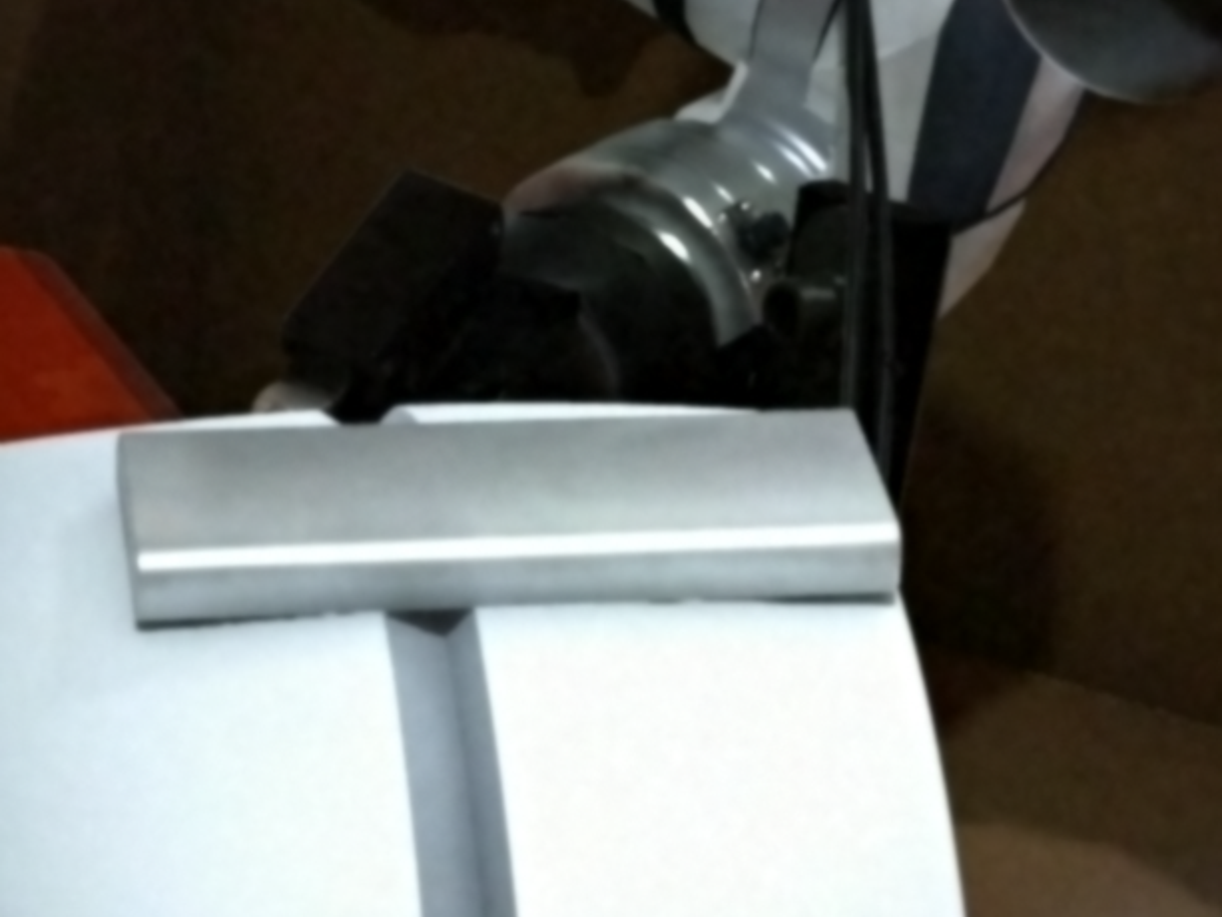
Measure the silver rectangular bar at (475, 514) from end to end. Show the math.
Physical span ≈ 9.0 cm
Edge pixels: (121, 526), (889, 502)
Span in the image = sqrt((889 - 121)^2 + (526 - 502)^2) = 768 px
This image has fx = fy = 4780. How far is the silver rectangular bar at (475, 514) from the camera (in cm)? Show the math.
Distance = focal length * physical span / span in the image = 4780 * 9.0 / 768 = 56.0 cm
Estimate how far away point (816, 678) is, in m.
0.551
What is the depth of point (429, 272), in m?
1.122
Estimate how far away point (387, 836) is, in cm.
52.8
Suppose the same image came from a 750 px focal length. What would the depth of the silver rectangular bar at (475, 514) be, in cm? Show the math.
Distance = focal length * physical span / span in the image = 750 * 9.0 / 768 = 8.8 cm
